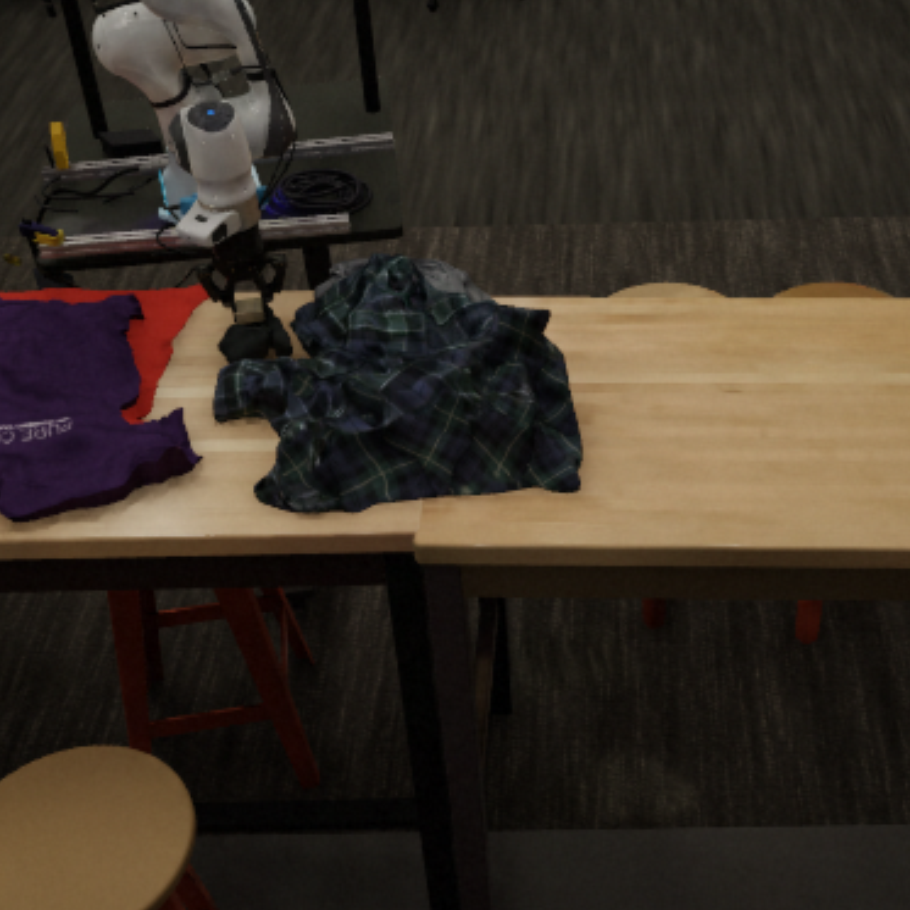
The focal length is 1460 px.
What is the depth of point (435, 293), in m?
2.197
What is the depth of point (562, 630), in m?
3.176
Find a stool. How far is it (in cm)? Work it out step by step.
Location: (269, 681)
Opposite edges: (122, 692), (289, 688)
Apparent size = √((289 − 122)² + (692 − 688)²) = 167 px
True size ≈ 30.0 cm
Distance from the camera = focal length × true size / apparent size = 1460 × 30.0 / 167 = 262.3 cm
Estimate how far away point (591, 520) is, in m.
1.992
